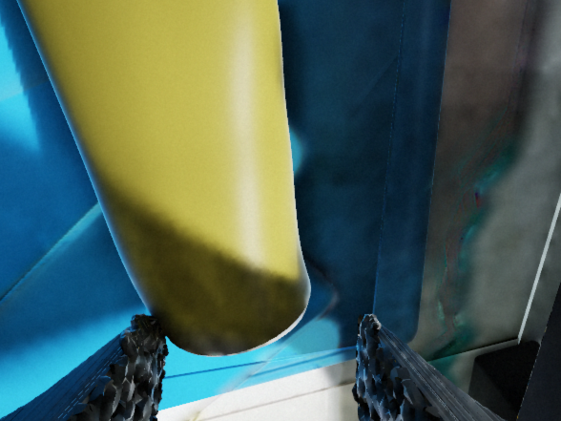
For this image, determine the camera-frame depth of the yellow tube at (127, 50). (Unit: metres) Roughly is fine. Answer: The yellow tube at (127, 50) appears at a camera distance of 0.07 metres.
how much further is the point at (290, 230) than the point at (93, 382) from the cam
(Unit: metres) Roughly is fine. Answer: Depth-wise, the point at (290, 230) exceeds the point at (93, 382) by 0.03 metres.
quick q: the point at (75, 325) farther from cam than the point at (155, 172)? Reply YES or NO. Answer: YES
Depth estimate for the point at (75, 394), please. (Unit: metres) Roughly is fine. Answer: The estimated depth of the point at (75, 394) from the camera is 0.06 metres.
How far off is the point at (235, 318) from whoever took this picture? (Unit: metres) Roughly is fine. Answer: Relative to the camera, the point at (235, 318) sits at a depth of 0.09 metres.
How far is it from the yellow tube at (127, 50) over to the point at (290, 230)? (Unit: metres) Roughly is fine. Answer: Measured in 3D, the distance from the yellow tube at (127, 50) to the point at (290, 230) is 0.05 metres.
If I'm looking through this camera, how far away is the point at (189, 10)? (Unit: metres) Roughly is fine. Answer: The estimated depth of the point at (189, 10) from the camera is 0.07 metres.
